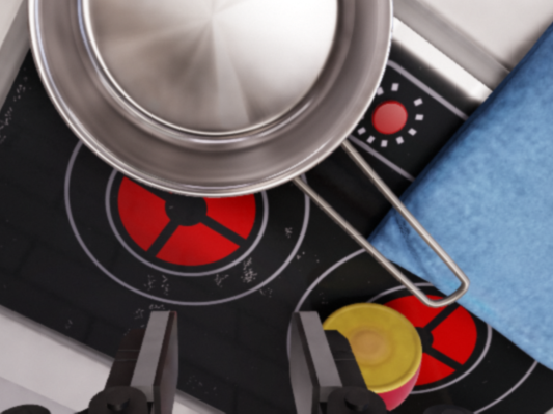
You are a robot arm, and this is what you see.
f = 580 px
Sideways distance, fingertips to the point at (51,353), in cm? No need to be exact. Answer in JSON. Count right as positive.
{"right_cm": -8}
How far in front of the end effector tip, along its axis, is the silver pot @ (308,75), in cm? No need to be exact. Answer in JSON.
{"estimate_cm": 6}
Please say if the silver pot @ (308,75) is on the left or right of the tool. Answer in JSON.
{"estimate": "right"}
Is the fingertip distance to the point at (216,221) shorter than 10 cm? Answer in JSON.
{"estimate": true}
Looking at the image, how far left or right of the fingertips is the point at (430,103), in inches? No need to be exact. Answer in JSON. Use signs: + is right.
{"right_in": 3}
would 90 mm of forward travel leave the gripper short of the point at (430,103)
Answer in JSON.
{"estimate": false}
